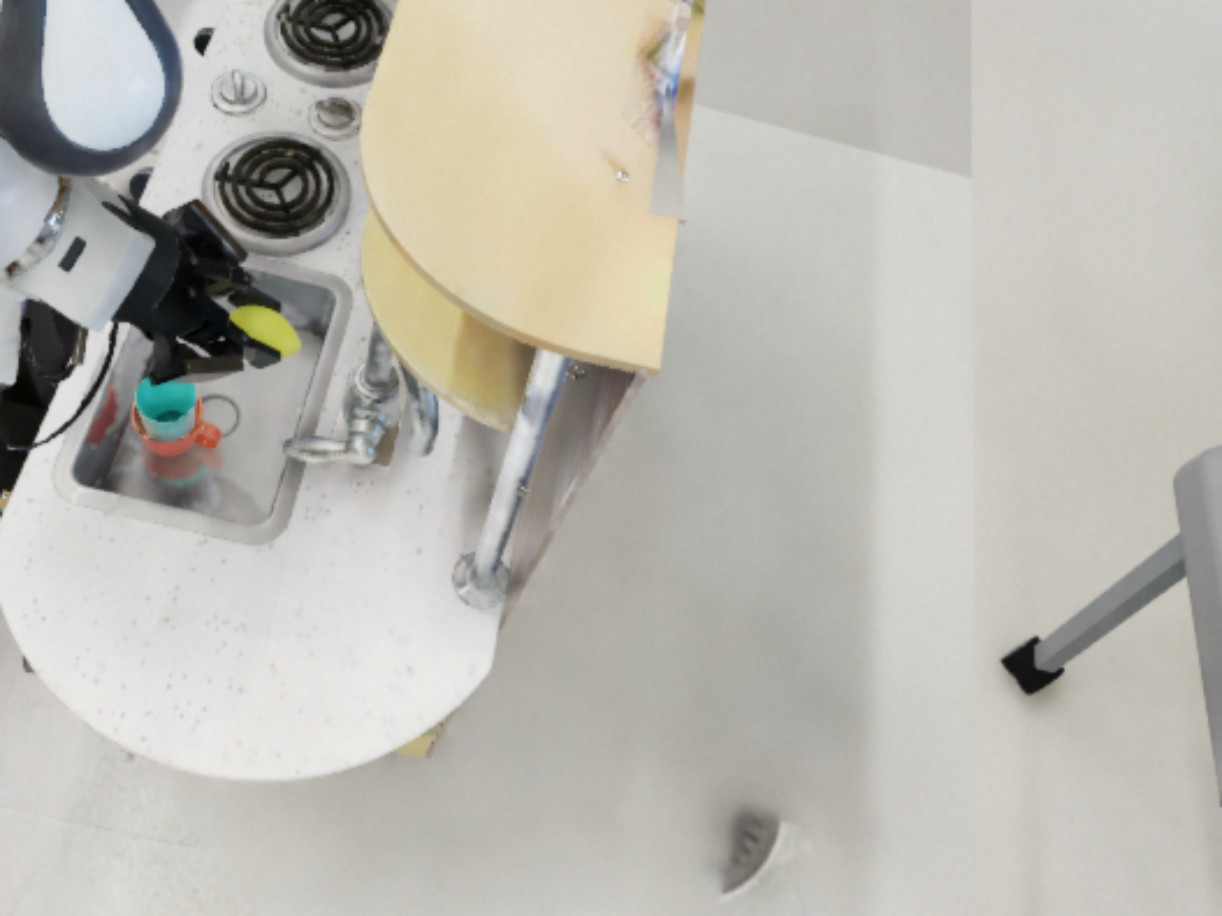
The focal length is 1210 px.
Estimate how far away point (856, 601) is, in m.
1.574
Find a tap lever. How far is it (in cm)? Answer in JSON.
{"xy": [300, 451], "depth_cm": 93.8}
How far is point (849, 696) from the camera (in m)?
1.506
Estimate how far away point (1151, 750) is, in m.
1.526
